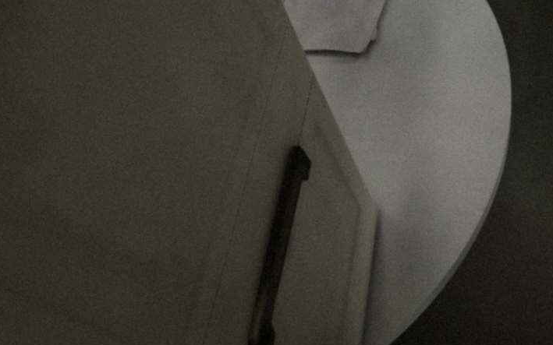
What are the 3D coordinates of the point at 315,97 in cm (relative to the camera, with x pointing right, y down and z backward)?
(3.2, -6.2, -45.8)

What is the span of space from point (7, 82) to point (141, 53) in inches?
2.88

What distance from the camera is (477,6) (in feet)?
2.536

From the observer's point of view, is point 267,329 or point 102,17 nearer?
point 102,17

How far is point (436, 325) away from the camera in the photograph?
51.10 inches

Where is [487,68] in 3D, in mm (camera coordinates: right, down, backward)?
(277, -137, -717)

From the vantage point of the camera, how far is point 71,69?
21.2cm

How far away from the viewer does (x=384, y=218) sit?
66.3cm

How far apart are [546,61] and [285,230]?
1.423m

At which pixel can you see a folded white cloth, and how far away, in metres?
(315,18), 0.861 metres

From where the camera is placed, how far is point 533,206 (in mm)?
1350

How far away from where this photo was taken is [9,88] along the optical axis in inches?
7.38

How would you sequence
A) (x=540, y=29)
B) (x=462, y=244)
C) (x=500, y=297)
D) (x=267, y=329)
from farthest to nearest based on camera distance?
(x=540, y=29)
(x=500, y=297)
(x=462, y=244)
(x=267, y=329)

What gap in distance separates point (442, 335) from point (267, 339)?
103.4cm

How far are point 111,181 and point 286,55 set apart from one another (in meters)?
0.201

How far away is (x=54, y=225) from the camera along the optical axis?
8.14 inches

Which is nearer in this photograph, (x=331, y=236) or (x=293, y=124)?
(x=293, y=124)

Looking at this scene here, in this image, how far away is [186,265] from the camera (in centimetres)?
28.8
